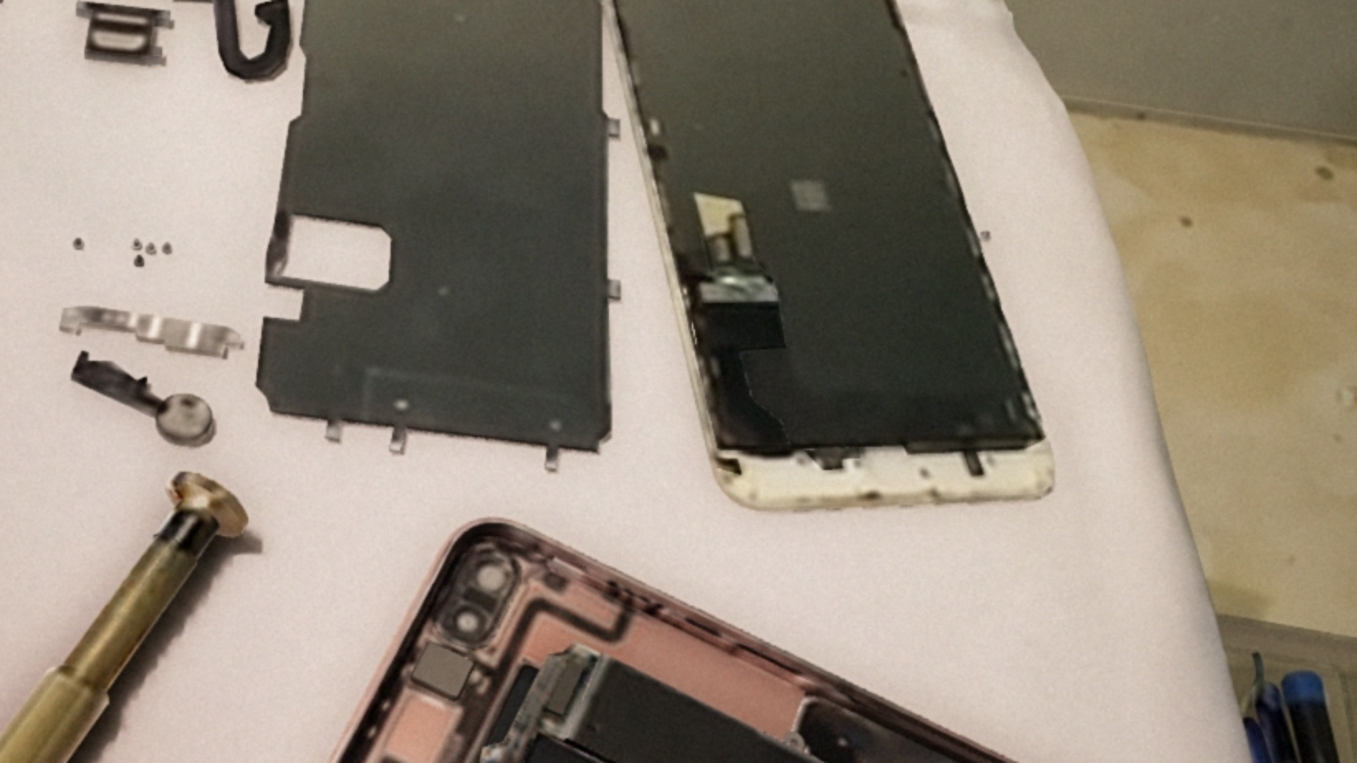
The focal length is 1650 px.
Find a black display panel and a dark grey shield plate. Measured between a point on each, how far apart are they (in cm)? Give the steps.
Black display panel: pixel (828, 368), depth ≈ 34.5 cm
Dark grey shield plate: pixel (431, 45), depth ≈ 36.5 cm
Gap across the image ≈ 11.2 cm
Depth gap = 36.5 - 34.5 = 2.0 cm
Straight-line distance = √(gap across the image² + depth gap²) = √(11.2² + 2.0²) = 11.4 cm
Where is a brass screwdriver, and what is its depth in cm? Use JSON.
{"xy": [63, 724], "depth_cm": 25.9}
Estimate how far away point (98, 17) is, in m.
0.344
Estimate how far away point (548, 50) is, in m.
0.374
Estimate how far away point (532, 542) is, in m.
0.305
